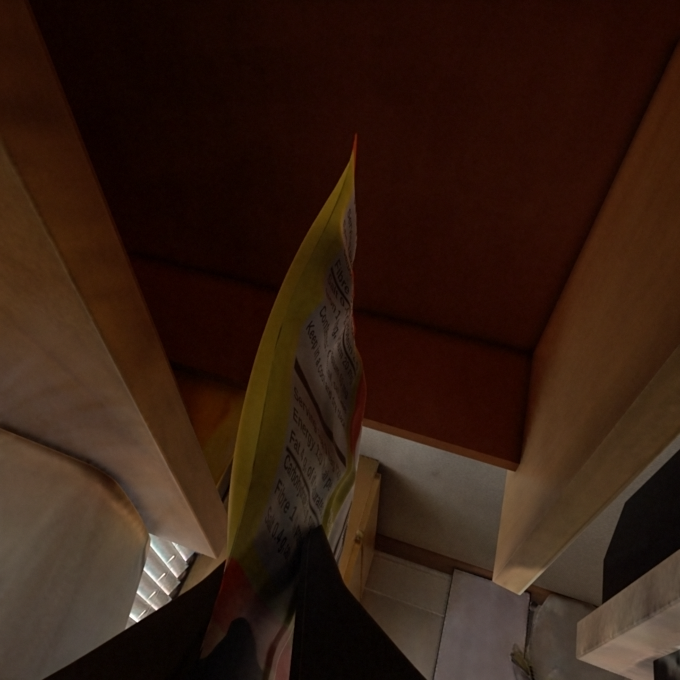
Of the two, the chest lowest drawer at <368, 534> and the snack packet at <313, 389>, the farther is the chest lowest drawer.
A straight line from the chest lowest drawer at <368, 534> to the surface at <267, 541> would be seventy-two inches long.
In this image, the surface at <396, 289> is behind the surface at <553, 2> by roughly seven inches.
